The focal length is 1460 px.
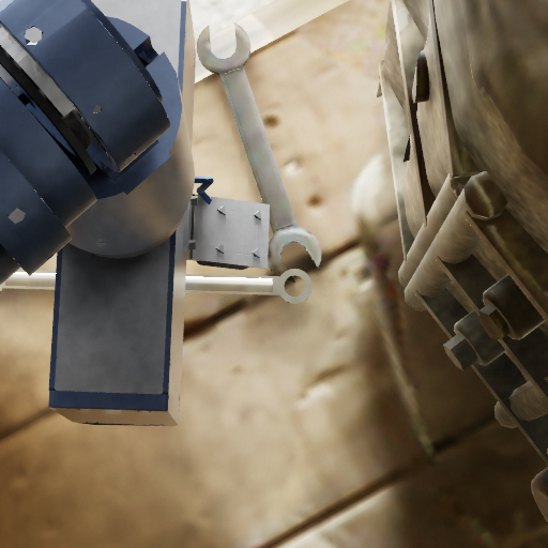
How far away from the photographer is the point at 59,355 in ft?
1.711

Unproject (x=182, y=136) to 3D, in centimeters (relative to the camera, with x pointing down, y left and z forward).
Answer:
(-4.2, 2.8, 44.2)

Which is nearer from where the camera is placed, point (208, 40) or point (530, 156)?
point (530, 156)

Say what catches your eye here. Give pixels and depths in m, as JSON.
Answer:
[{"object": "silver combination wrench", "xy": [273, 282], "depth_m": 0.701}, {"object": "grey open-end wrench", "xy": [243, 104], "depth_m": 0.719}]

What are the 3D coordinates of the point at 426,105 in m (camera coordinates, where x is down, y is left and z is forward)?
(-0.064, -0.058, 0.558)

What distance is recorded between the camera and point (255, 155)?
2.345 ft

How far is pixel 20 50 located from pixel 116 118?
0.095ft

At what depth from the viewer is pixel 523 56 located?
1.419 feet

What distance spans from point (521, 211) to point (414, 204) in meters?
0.145

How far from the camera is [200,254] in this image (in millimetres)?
591

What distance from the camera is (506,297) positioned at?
1.731 feet

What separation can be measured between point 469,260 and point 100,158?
216 millimetres

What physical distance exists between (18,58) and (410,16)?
10.59 inches

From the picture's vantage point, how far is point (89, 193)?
14.88 inches

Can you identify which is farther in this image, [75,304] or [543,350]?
[543,350]

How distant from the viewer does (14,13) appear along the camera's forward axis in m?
0.360

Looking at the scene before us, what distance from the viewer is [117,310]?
524 millimetres
